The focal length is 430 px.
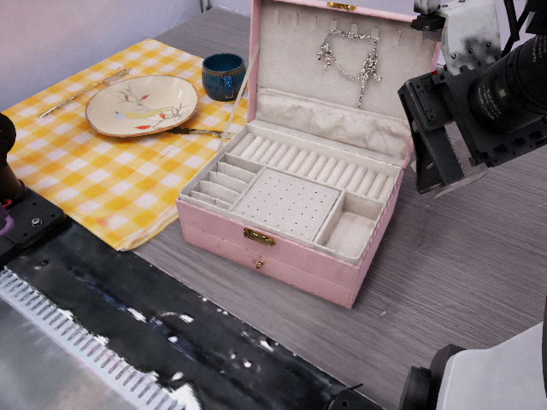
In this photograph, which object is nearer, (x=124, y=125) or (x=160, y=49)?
(x=124, y=125)

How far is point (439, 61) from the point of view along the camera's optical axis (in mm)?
935

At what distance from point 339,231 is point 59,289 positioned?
1.122ft

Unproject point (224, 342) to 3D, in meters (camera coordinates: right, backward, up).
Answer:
(-0.053, -0.464, -0.148)

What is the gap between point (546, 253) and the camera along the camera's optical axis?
547 mm

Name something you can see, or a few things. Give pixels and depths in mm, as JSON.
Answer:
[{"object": "silver jewelry chain", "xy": [373, 50], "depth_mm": 506}, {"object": "dark blue mug", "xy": [219, 87], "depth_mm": 782}, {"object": "beige plate", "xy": [161, 94], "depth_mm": 817}, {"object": "pink jewelry box", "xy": [342, 150], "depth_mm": 563}]

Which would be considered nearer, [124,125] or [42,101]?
[124,125]

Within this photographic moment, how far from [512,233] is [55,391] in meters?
0.571

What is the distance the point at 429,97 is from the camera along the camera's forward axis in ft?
1.281

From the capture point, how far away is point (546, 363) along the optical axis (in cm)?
8.4

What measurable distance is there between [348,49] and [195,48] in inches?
21.74

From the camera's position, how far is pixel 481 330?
472 millimetres

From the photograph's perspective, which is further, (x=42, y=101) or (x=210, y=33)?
(x=210, y=33)

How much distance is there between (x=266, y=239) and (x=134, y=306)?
6.85 inches

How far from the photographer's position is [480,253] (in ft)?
1.798

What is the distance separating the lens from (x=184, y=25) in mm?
1071

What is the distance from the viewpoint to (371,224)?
0.524 m

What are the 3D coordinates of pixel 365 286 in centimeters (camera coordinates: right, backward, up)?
(10.9, -51.4, -9.7)
